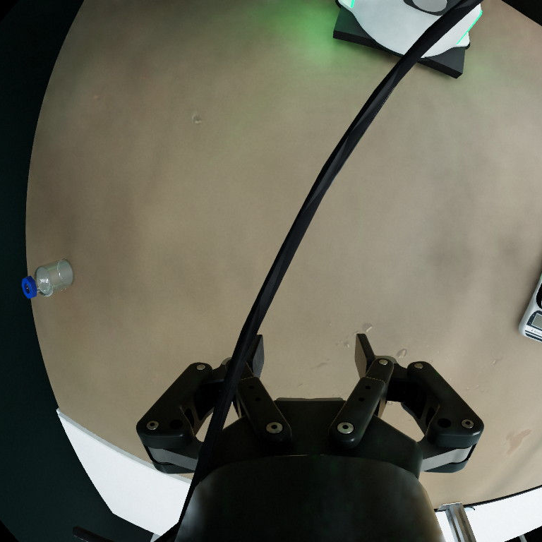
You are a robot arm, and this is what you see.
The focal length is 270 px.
**Is the spot at pixel (459, 97) on the gripper's right or left side?**
right

**Estimate how much forward motion is left before the fingertips come level with the spot at pixel (459, 97). Use cm. Roughly is fine. Number only.**
16

**If the gripper moves 12 cm in the direction it points, is it still short of the spot at pixel (476, 340), or not?**
yes

**Say the depth of the spot at pixel (412, 248). Use cm. Roughly is fine. Number only.**
35

**how much sideways and how much vertical for the gripper to target the spot at pixel (476, 340)
Use cm. Roughly is fine.**
27 to the right, 10 down

